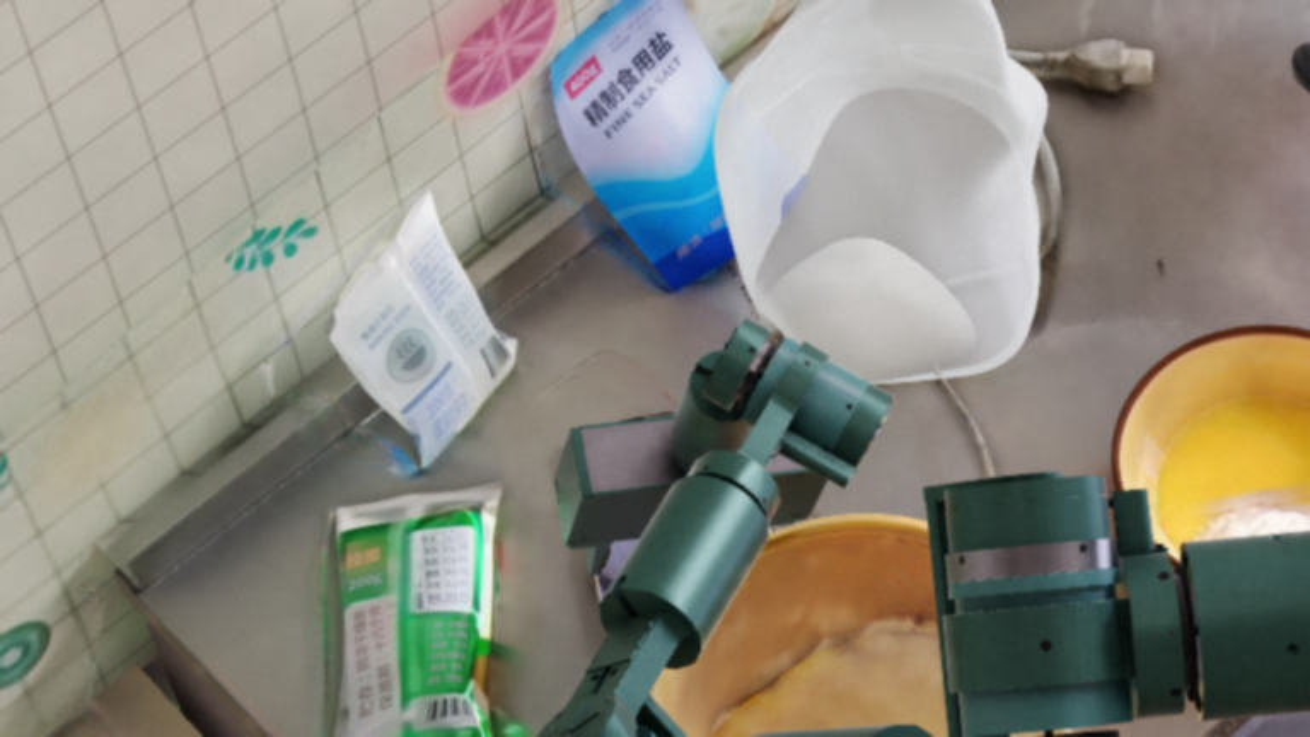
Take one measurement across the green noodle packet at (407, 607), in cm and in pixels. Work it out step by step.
Physical size ≈ 9.6 cm
Opposite edges: (342, 607), (497, 608)
Size in pixels = √((497 − 342)² + (608 − 607)²) = 155 px
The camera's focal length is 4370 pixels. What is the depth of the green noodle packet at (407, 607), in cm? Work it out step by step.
Distance from the camera = focal length × physical size / size in pixels = 4370 × 9.6 / 155 = 270.7 cm
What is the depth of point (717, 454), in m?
2.358
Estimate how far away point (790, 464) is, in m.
2.547
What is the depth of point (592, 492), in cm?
252.4
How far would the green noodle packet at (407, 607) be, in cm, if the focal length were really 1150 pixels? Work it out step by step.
Distance from the camera = focal length × physical size / size in pixels = 1150 × 9.6 / 155 = 71.2 cm
